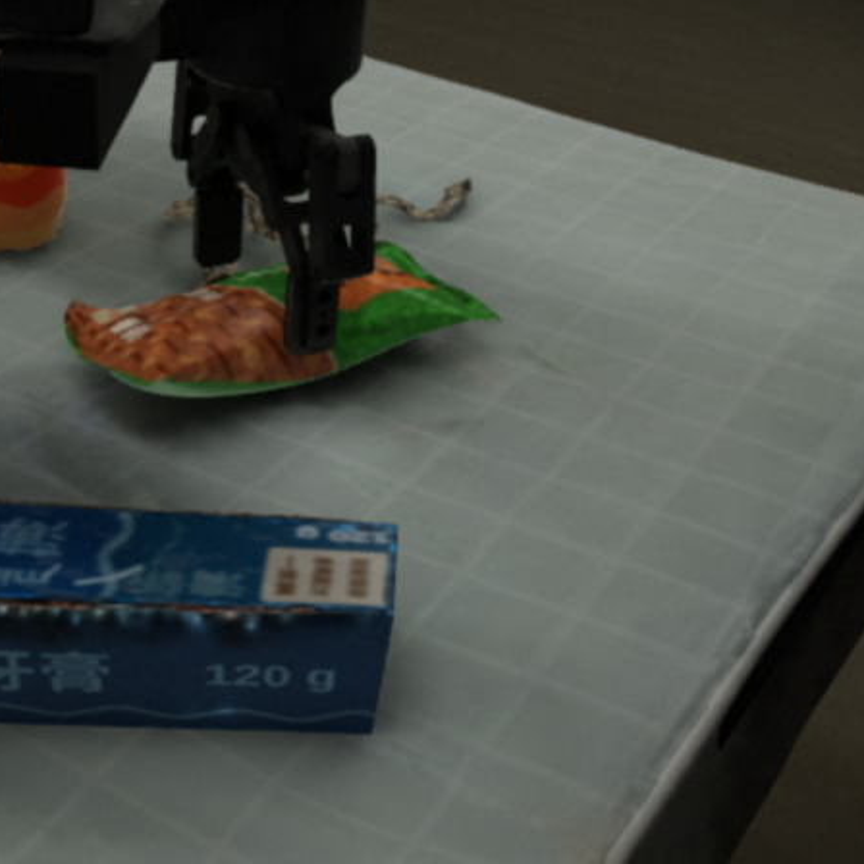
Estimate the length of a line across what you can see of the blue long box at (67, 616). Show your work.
Physical size ≈ 7.0 cm
Endpoints: (65, 724), (71, 505)
Apparent size = sqrt((71 - 65)^2 + (724 - 505)^2) = 219 px
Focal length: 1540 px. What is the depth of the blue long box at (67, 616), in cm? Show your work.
Depth = focal length * physical size / apparent size = 1540 * 7.0 / 219 = 49.2 cm
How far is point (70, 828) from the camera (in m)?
0.46
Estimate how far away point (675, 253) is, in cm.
85.4
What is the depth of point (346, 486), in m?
0.63
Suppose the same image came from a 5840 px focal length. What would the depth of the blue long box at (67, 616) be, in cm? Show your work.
Depth = focal length * physical size / apparent size = 5840 * 7.0 / 219 = 186.7 cm
